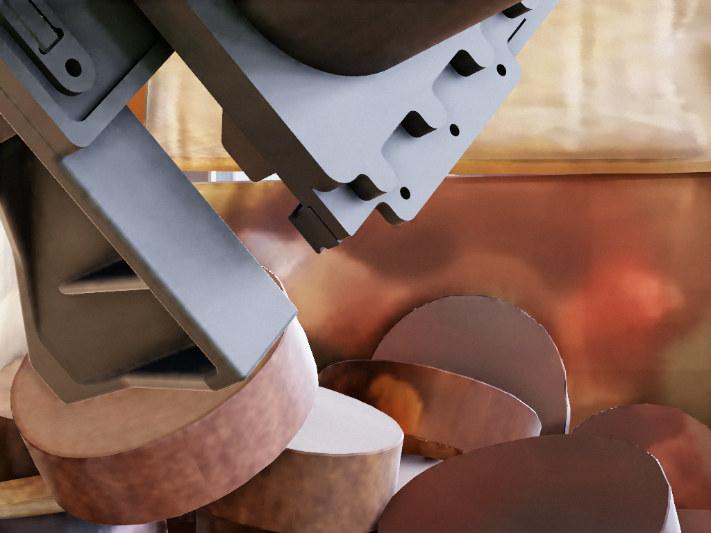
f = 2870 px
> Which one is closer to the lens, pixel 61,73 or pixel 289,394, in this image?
pixel 61,73
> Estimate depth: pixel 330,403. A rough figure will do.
~0.65 m
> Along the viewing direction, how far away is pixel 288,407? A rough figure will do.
~0.60 m
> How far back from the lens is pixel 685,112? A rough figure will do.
~0.76 m
